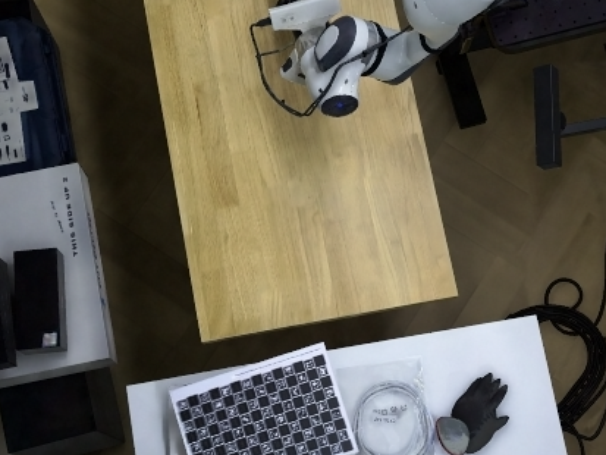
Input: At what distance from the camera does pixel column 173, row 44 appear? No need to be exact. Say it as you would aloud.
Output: Two hundred fifty-nine centimetres.
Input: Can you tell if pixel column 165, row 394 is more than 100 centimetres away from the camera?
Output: Yes.
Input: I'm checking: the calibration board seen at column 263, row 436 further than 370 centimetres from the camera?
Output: No.
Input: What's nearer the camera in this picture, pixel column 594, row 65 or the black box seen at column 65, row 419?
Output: The black box seen at column 65, row 419.
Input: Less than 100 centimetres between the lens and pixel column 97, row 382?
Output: No.
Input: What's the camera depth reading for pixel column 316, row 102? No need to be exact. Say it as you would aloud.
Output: Two hundred twenty-five centimetres.
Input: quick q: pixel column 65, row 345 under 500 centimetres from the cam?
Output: Yes.
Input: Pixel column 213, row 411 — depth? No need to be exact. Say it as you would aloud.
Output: Two hundred thirty centimetres.
